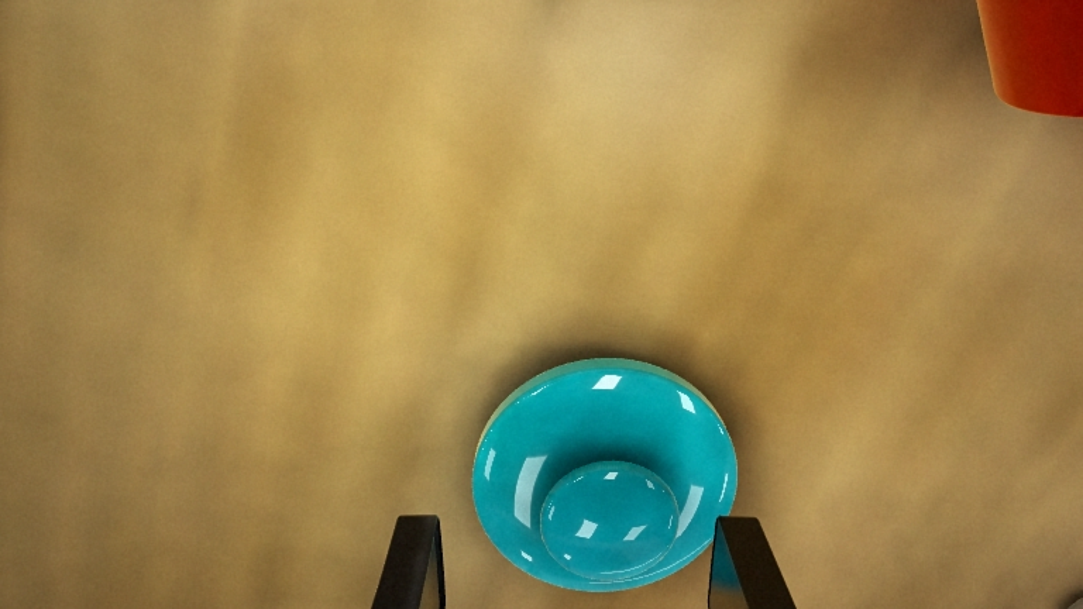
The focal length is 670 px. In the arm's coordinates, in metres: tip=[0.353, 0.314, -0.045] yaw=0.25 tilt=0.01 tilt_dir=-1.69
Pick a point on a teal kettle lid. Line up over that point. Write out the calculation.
Teal kettle lid: pixel (609, 506)
Spot straight below the gripper: (573, 529)
Gap right in the picture ≈ 0.007 m
Gap up in the picture ≈ 0.006 m
Picture right, in the arm's axes = (cos(yaw), sin(yaw)) = (cos(0.25), sin(0.25)) = (0.969, 0.247)
Picture up, in the arm's axes = (-sin(yaw), cos(yaw)) = (-0.247, 0.969)
Move = gap right × picture right + gap up × picture up = 0.007 × (0.969, 0.247) + 0.006 × (-0.247, 0.969) = (0.005, 0.008) m
Target = tip + move = (0.353, 0.314) + (0.005, 0.008) = (0.358, 0.322) m
Distance to move = √(0.005² + 0.008²) = 0.009 m
Lined up before the move (within 0.02 m)? 0.009 < 0.02, so yes
